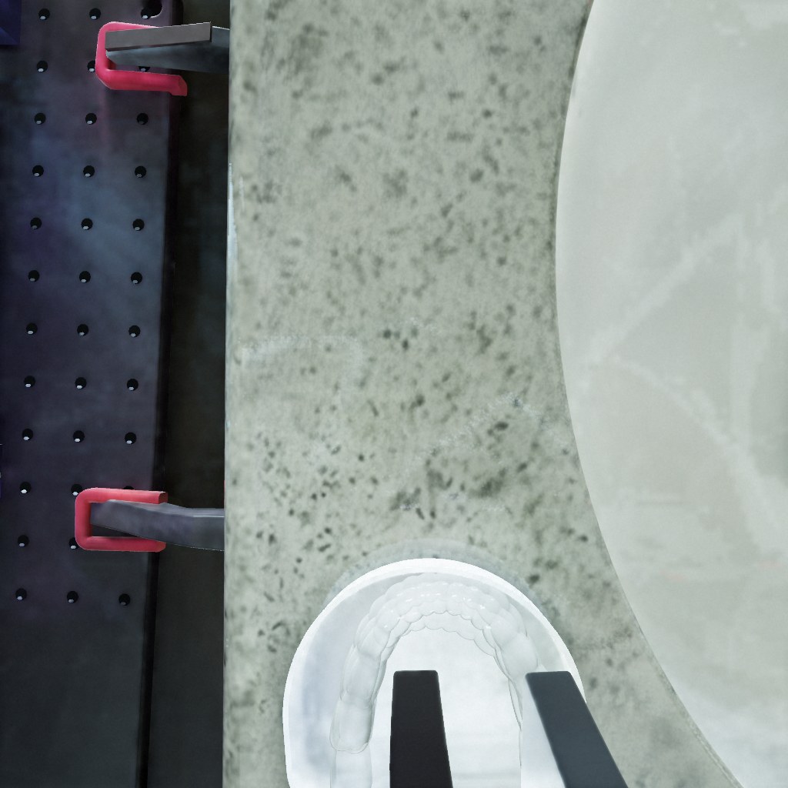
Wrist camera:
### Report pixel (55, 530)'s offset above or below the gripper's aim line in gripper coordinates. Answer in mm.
21mm down

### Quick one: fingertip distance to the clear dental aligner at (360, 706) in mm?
69mm

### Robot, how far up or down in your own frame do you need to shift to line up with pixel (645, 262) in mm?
104mm up

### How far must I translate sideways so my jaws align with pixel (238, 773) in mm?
59mm to the left

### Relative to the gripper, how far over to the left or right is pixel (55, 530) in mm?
171mm to the left

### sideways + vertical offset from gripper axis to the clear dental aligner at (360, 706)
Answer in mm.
22mm to the left; 30mm down

